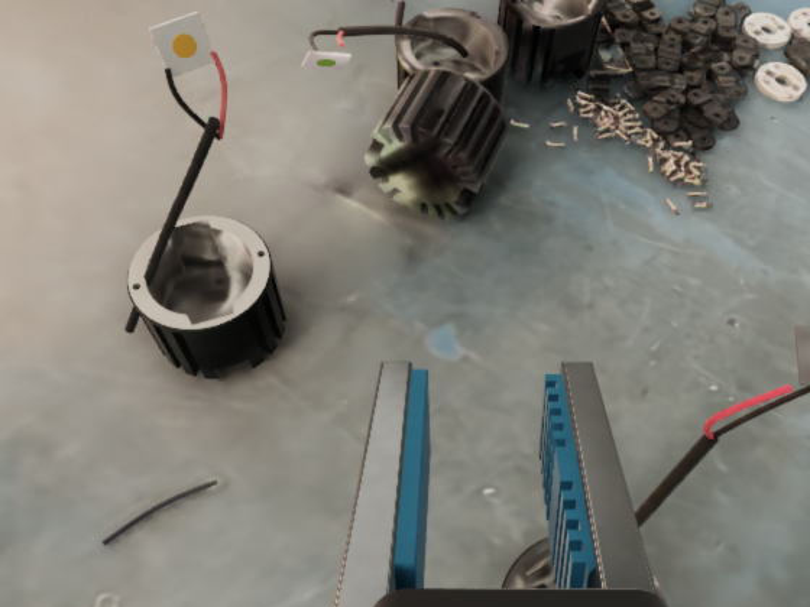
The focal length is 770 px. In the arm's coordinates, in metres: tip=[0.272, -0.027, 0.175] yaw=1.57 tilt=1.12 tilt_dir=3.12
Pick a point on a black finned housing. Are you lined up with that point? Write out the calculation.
Black finned housing: at (222, 310)
Spot straight below the gripper: (455, 570)
Offset right in the picture ≈ -0.091 m
Offset up in the picture ≈ 0.094 m
Picture right, in the arm's axes = (cos(yaw), sin(yaw)) = (cos(1.57), sin(1.57)) = (0.001, 1.000)
Picture up, in the arm's axes = (-sin(yaw), cos(yaw)) = (-1.000, 0.001)
Move = offset right × picture right + offset up × picture up = -0.091 × (0.001, 1.000) + 0.094 × (-1.000, 0.001) = (-0.094, -0.091) m
Target = tip + move = (0.272, -0.027) + (-0.094, -0.091) = (0.178, -0.118) m
Distance to move = √((-0.094)² + (-0.091)²) = 0.131 m
Lined up (within 0.02 m)? 0.131 ≥ 0.02, so no
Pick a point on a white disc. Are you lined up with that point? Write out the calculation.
White disc: at (781, 91)
Spot straight below the gripper: (455, 570)
Offset right in the picture ≈ 0.162 m
Offset up in the picture ≈ 0.239 m
Picture right, in the arm's axes = (cos(yaw), sin(yaw)) = (cos(1.57), sin(1.57)) = (0.001, 1.000)
Picture up, in the arm's axes = (-sin(yaw), cos(yaw)) = (-1.000, 0.001)
Move = offset right × picture right + offset up × picture up = 0.162 × (0.001, 1.000) + 0.239 × (-1.000, 0.001) = (-0.239, 0.162) m
Target = tip + move = (0.272, -0.027) + (-0.239, 0.162) = (0.033, 0.135) m
Distance to move = √((-0.239)² + 0.162²) = 0.289 m
Lined up (within 0.02 m)? 0.289 ≥ 0.02, so no
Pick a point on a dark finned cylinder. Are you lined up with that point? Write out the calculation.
Dark finned cylinder: at (427, 153)
Spot straight below the gripper: (455, 570)
Offset right in the picture ≈ -0.014 m
Offset up in the picture ≈ 0.155 m
Picture right, in the arm's axes = (cos(yaw), sin(yaw)) = (cos(1.57), sin(1.57)) = (0.001, 1.000)
Picture up, in the arm's axes = (-sin(yaw), cos(yaw)) = (-1.000, 0.001)
Move = offset right × picture right + offset up × picture up = -0.014 × (0.001, 1.000) + 0.155 × (-1.000, 0.001) = (-0.155, -0.014) m
Target = tip + move = (0.272, -0.027) + (-0.155, -0.014) = (0.117, -0.041) m
Distance to move = √((-0.155)² + (-0.014)²) = 0.156 m
Lined up (within 0.02 m)? 0.156 ≥ 0.02, so no
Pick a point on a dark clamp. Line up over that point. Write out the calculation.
Dark clamp: at (695, 133)
Spot straight below the gripper: (455, 570)
Offset right in the picture ≈ 0.113 m
Offset up in the picture ≈ 0.207 m
Picture right, in the arm's axes = (cos(yaw), sin(yaw)) = (cos(1.57), sin(1.57)) = (0.001, 1.000)
Picture up, in the arm's axes = (-sin(yaw), cos(yaw)) = (-1.000, 0.001)
Move = offset right × picture right + offset up × picture up = 0.113 × (0.001, 1.000) + 0.207 × (-1.000, 0.001) = (-0.207, 0.113) m
Target = tip + move = (0.272, -0.027) + (-0.207, 0.113) = (0.065, 0.086) m
Distance to move = √((-0.207)² + 0.113²) = 0.236 m
Already lined up (within 0.02 m)? 0.236 ≥ 0.02, so no
